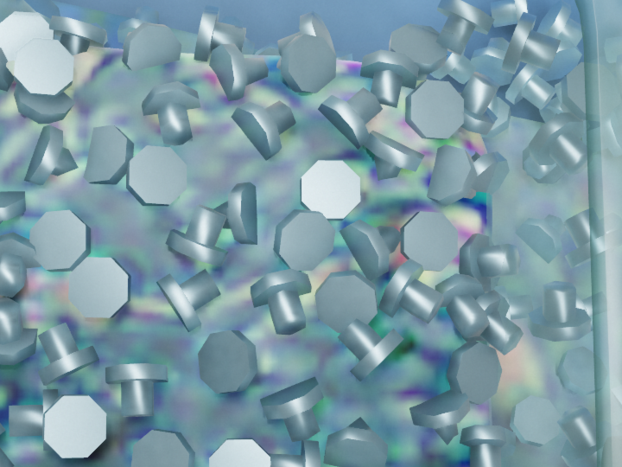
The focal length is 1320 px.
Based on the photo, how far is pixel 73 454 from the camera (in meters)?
0.119

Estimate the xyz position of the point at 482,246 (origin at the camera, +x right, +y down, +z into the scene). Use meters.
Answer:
(0.017, 0.001, 0.131)

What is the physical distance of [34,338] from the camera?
0.123m

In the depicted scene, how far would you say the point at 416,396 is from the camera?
0.125m

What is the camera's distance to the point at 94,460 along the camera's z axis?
4.80 inches

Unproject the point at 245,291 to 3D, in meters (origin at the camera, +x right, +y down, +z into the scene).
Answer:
(-0.006, 0.005, 0.125)

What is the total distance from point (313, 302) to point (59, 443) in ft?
0.089

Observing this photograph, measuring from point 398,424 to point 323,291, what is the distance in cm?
1.5

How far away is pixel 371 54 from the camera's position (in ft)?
0.430

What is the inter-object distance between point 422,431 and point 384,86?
0.034 metres

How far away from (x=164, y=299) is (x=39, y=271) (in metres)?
0.012

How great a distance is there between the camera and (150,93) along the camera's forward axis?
0.128m

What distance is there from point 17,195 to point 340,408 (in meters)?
0.037

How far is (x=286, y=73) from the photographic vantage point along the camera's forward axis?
5.08 inches

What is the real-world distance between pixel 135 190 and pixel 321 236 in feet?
0.060

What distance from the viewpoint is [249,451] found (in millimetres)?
121

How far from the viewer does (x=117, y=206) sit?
0.413ft

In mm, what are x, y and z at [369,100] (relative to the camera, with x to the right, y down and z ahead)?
(6, -13, 128)
